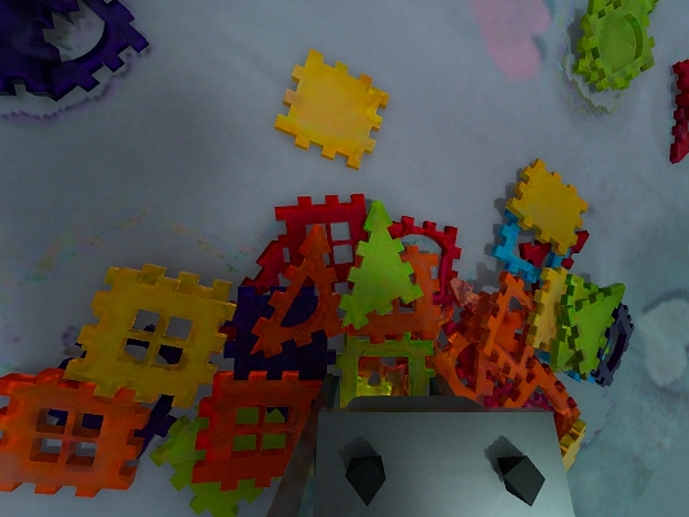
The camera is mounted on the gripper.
What's the distance from my viewpoint to point (x=552, y=465)? [inches]
=> 0.9
I need to know if the orange window at (x=212, y=441) is closer than 3 inches to the camera. True or false?
=> false
Depth estimate for the purple toy tile at (x=157, y=418), please. [inches]
=> 4.6
What's the range from the camera to point (x=307, y=102)? [inches]
=> 5.0
Tell me if point (x=366, y=384) is beyond 10 inches from the camera. True or false?
=> false
What is the distance between the camera and point (x=69, y=20)? [inches]
=> 4.5
Depth to point (x=507, y=287), please. [inches]
=> 4.9
